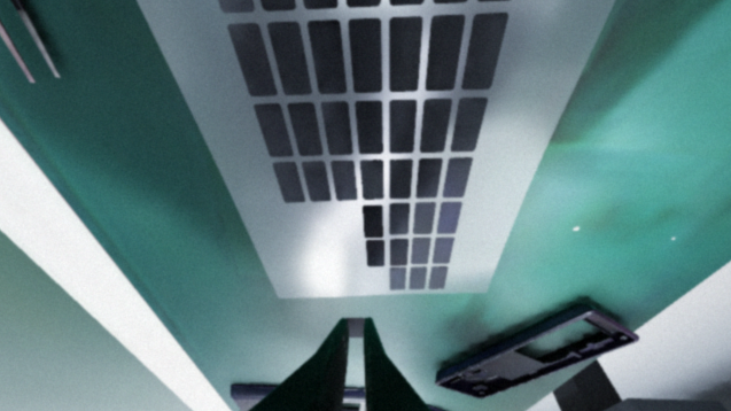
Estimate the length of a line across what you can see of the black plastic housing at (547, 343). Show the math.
Physical size ≈ 12.7 cm
Edges: (436, 385), (613, 319)
Apparent size = √((613 - 436)² + (385 - 319)²) = 189 px
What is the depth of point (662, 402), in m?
0.269
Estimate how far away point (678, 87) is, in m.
0.085
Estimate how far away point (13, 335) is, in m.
0.190
